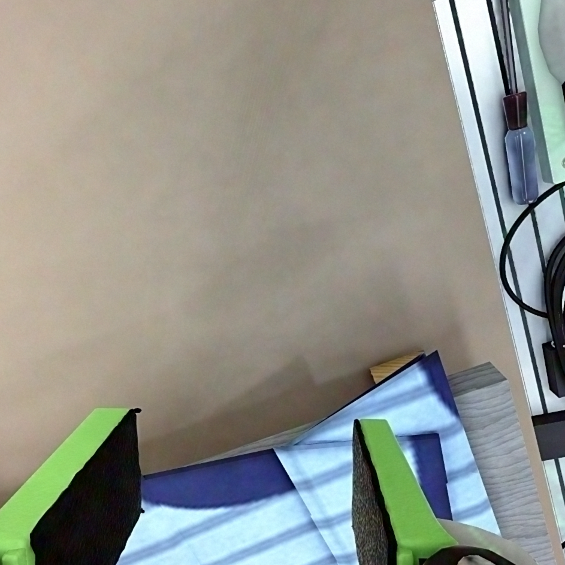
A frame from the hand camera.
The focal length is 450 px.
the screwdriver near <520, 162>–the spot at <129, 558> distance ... 16.5 in
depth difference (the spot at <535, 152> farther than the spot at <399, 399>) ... 8.1 in
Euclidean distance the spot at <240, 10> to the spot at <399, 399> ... 8.9 in
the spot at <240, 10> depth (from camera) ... 10.0 in
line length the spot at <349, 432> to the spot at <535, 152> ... 13.6 in
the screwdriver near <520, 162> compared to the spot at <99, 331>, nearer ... The spot at <99, 331>
